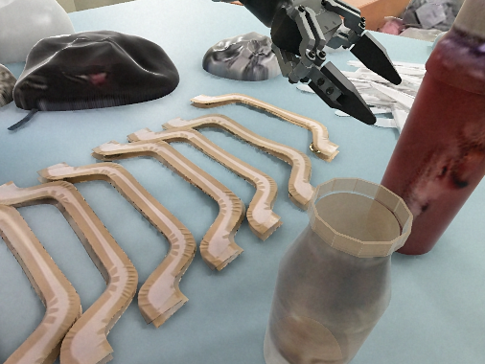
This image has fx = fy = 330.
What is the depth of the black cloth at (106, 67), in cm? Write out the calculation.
True span ≈ 29.0 cm
Opposite edges: (14, 87), (167, 54)
Span in pixels = √((167 - 14)² + (87 - 54)²) = 157 px
Distance from the camera = focal length · true span / span in pixels = 330 · 29.0 / 157 = 61.0 cm
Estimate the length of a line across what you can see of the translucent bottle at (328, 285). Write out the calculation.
True span ≈ 6.0 cm
Opposite edges: (278, 271), (388, 303)
Span in pixels = √((388 - 278)² + (303 - 271)²) = 115 px
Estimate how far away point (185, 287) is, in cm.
30.4
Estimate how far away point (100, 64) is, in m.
0.562
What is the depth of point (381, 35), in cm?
93.4
